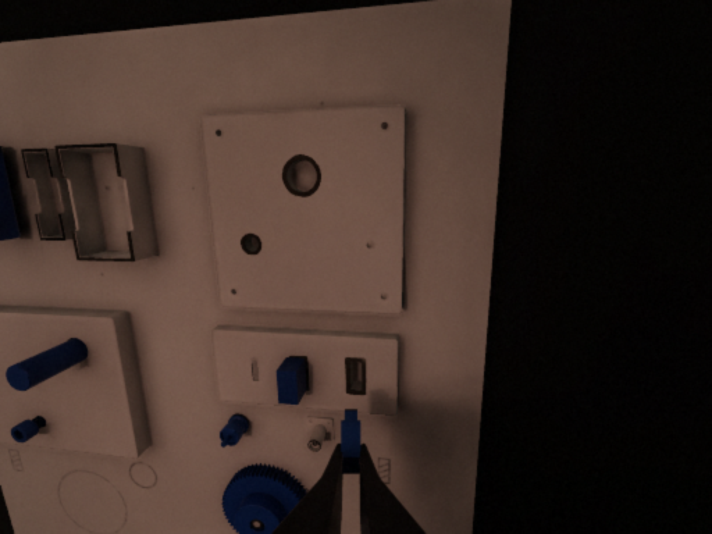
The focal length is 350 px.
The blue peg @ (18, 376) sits 19.5 centimeters from the camera.
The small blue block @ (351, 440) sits 16.1 centimeters from the camera.
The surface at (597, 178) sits 17.8 centimeters from the camera.
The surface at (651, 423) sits 20.0 centimeters from the camera.
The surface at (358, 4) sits 17.8 centimeters from the camera.
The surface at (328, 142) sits 18.1 centimeters from the camera.
